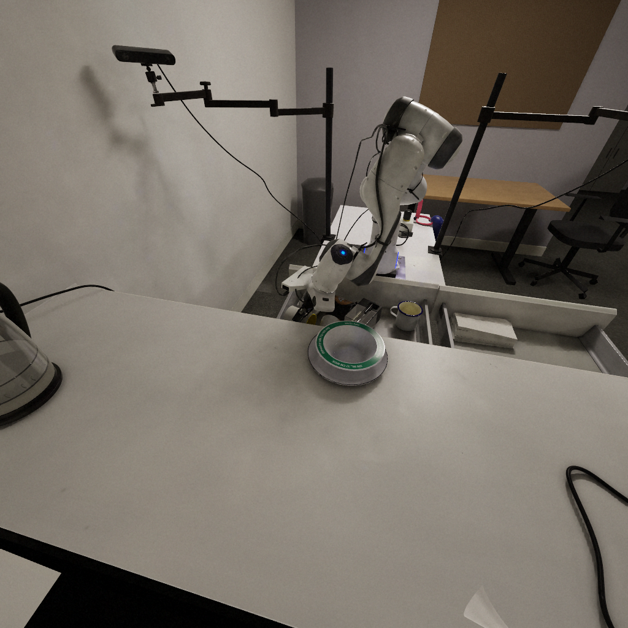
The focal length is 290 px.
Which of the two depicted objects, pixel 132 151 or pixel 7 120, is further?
pixel 132 151

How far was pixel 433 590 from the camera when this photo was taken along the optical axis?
0.40m

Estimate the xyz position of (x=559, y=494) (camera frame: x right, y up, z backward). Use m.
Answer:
(0.420, -0.308, -0.495)

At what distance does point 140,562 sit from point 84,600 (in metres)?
1.04

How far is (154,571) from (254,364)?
0.39 metres

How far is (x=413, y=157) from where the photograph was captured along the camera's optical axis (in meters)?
0.71

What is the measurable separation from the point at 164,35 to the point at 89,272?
98.3cm

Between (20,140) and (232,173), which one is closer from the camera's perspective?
(20,140)

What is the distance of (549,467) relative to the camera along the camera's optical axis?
529 mm

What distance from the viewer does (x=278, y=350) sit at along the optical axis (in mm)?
740

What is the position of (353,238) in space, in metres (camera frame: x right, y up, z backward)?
(0.220, 0.422, -1.613)

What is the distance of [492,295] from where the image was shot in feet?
3.53

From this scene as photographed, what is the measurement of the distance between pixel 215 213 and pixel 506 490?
175.6cm

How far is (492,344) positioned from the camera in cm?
104.7

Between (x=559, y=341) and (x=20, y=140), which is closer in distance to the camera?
(x=20, y=140)

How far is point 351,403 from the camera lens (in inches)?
24.55

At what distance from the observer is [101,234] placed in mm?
1011
